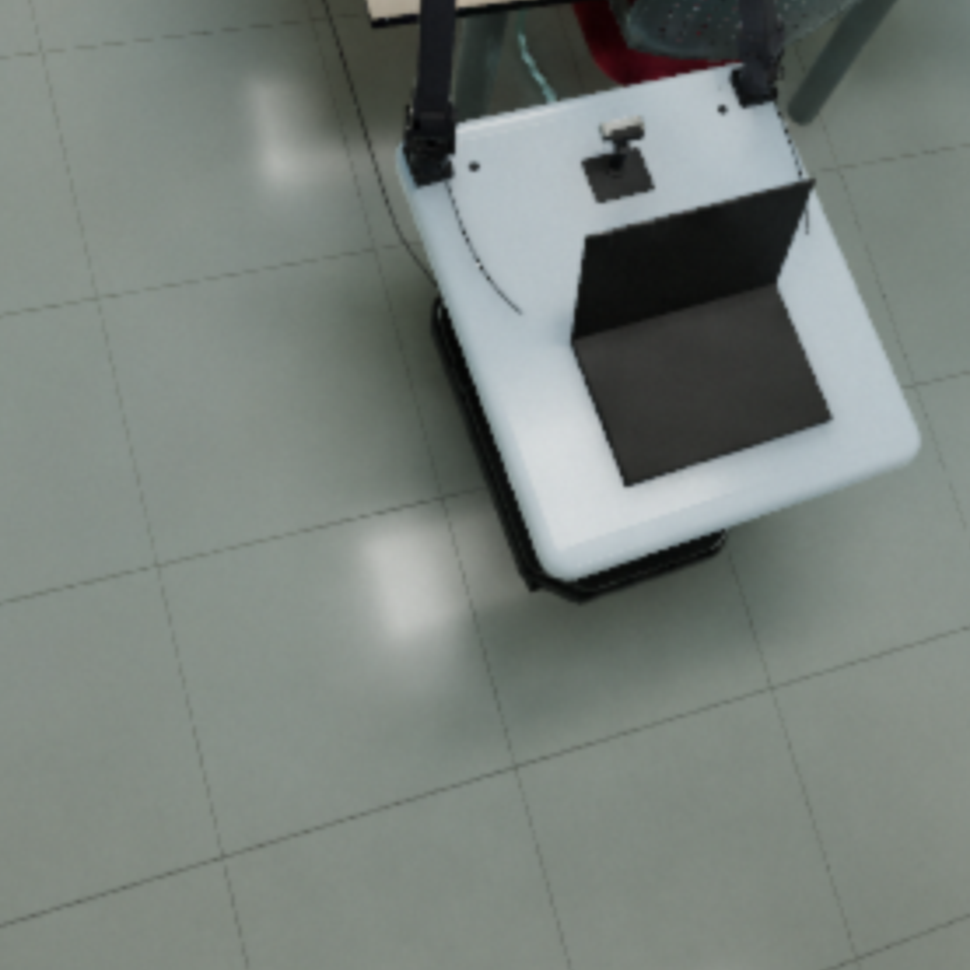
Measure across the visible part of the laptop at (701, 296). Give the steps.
Real span ~ 40.8 cm
Edges: (679, 210), (741, 451)
Apparent span = sqrt((741 - 679)**2 + (451 - 210)**2) = 249 px
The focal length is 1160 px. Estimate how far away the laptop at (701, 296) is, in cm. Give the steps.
Distance = focal length * real span / apparent span = 1160 * 40.8 / 249 = 190.1 cm
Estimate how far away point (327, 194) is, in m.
2.661
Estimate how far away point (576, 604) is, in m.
2.558
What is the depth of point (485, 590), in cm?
252.2
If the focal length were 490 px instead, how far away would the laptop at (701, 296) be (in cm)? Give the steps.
Distance = focal length * real span / apparent span = 490 * 40.8 / 249 = 80.3 cm
